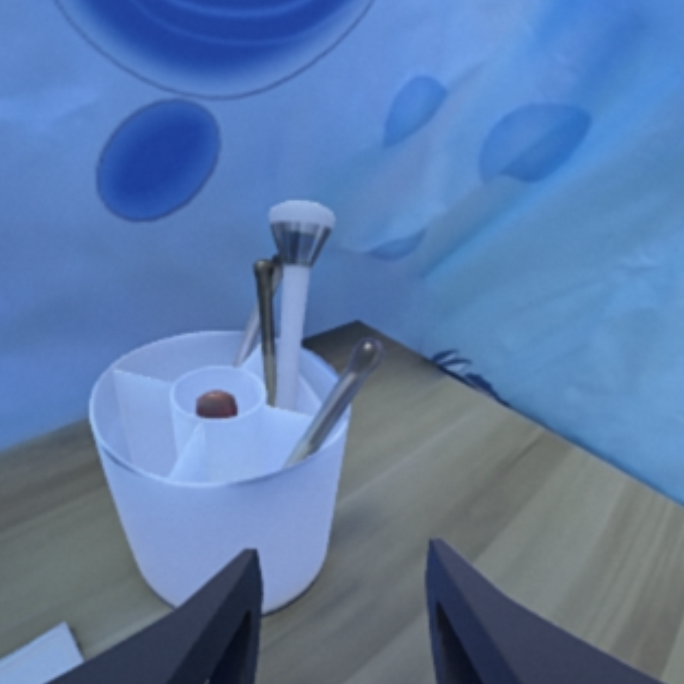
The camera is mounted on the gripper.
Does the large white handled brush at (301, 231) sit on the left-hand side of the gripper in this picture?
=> yes
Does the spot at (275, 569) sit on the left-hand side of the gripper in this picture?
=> yes
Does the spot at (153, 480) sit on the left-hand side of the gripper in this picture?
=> yes
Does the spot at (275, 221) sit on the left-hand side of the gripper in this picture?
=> yes
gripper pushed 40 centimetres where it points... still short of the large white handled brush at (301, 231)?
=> no
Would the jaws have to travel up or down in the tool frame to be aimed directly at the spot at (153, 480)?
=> Down.
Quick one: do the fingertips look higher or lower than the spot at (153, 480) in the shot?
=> Lower.
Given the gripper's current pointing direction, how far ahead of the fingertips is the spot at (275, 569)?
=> About 3.1 inches.
